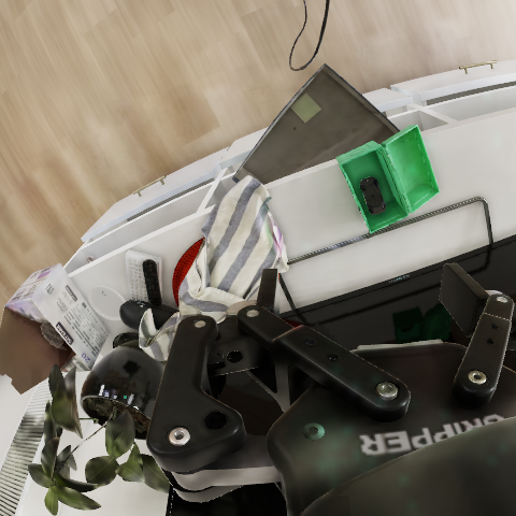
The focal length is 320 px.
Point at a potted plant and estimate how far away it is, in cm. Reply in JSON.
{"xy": [130, 393], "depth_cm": 59.5}
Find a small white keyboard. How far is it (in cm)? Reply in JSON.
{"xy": [135, 268], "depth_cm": 63.4}
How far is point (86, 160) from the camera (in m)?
1.09
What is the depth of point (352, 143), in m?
0.72
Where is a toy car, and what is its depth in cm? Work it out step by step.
Location: (368, 183)
Endpoints: (366, 177), (378, 213)
Apparent span = sqrt((378 - 366)^2 + (213 - 177)^2) = 38 px
Real span ≈ 7.0 cm
Depth = focal length * real span / apparent span = 320 * 7.0 / 38 = 58.9 cm
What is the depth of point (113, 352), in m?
0.69
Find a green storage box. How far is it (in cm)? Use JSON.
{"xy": [409, 176], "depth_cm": 55.6}
